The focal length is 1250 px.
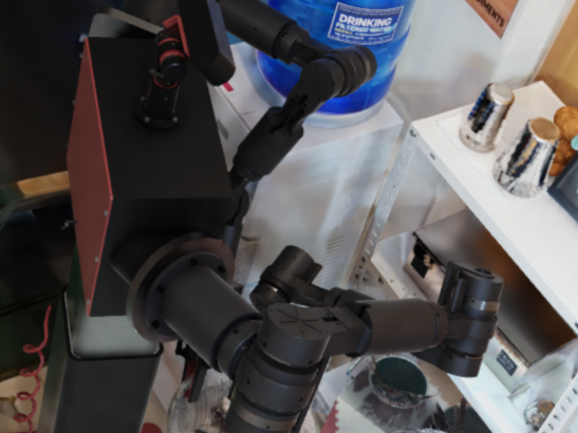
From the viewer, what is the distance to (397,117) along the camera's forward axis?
2.38 meters

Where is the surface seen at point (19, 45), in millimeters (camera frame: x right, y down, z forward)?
(-707, -449, 3317)

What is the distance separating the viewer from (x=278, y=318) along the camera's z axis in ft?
5.03

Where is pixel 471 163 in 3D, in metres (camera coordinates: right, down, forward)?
(0.291, -0.085, 1.975)

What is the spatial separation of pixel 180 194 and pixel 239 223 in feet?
1.68

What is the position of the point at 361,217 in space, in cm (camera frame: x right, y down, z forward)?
(14.9, 0.1, 254.7)

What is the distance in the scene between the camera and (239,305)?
63.50 inches

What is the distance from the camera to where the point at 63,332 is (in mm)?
2108

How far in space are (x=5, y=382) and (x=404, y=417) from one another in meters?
1.01

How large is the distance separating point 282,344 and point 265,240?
2.994 ft

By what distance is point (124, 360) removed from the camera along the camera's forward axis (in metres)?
2.09

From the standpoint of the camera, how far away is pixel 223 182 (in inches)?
67.45

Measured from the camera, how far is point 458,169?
1.96m

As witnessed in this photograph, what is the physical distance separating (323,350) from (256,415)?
116 millimetres

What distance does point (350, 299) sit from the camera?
1853 mm

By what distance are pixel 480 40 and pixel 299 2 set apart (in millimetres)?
321

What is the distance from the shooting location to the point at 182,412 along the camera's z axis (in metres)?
2.28

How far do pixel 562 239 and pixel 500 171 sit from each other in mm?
144
